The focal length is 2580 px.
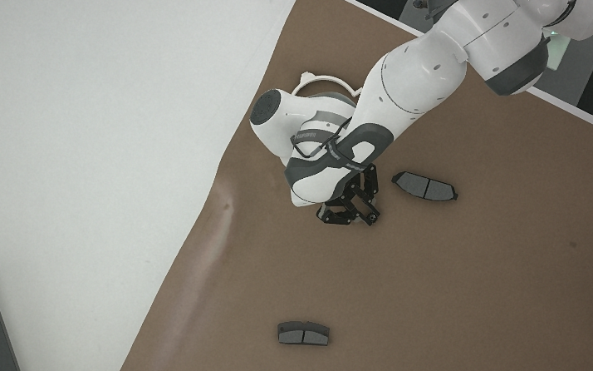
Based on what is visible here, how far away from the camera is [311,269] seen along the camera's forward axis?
4477 millimetres

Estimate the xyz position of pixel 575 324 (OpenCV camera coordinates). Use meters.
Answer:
(0.482, 0.241, 4.469)

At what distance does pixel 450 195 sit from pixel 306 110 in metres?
0.392

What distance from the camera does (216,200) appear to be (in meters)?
4.481

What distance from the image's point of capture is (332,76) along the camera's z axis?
450.3 centimetres

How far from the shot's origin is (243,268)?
447.7 centimetres

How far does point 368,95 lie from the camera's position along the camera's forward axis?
402.2 centimetres

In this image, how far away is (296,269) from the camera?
4477 mm

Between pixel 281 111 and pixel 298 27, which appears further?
pixel 298 27

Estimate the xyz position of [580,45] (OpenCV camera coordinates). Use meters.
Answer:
(0.574, -0.283, 5.226)

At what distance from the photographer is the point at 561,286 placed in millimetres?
4474

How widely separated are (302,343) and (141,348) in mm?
279

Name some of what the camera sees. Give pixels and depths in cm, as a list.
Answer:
- dark grey curved block (316, 338): 445.1 cm

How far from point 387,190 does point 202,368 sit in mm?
445

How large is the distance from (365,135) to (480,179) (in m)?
0.509

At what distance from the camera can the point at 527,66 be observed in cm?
391.0

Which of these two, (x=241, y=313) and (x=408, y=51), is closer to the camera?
(x=408, y=51)
